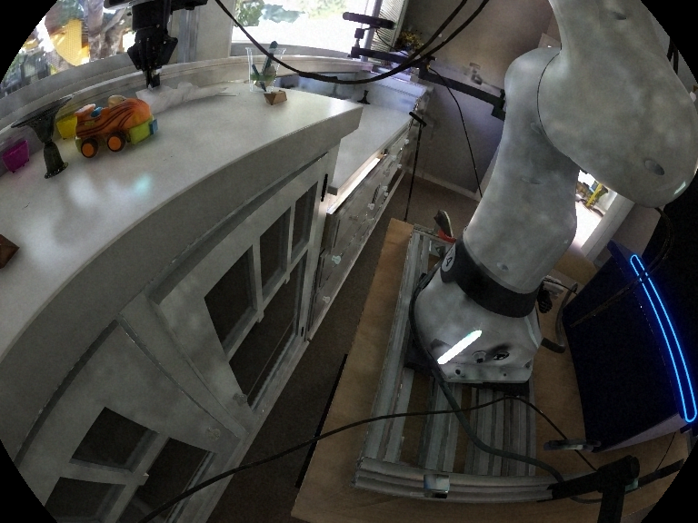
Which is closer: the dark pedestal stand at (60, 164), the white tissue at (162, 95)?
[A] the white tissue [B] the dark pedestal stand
[B]

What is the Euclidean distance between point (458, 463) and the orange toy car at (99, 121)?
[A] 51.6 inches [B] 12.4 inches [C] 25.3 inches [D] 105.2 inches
[C]

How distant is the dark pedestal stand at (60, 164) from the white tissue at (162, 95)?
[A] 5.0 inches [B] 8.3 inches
[B]

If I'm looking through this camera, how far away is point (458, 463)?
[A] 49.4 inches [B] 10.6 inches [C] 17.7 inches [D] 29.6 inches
[B]

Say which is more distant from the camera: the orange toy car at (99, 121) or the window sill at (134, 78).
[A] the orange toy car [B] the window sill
[B]

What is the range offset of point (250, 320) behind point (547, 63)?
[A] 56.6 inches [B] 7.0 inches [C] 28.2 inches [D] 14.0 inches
[D]

